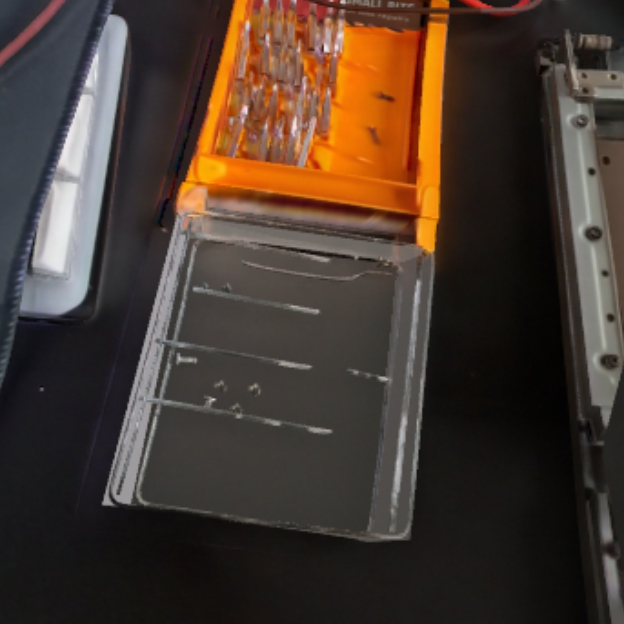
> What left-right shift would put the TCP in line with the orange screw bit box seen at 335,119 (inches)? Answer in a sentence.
The left/right gap between the gripper fingers and the orange screw bit box seen at 335,119 measures 1.5 in right.
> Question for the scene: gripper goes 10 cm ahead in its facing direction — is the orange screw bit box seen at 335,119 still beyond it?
Yes.
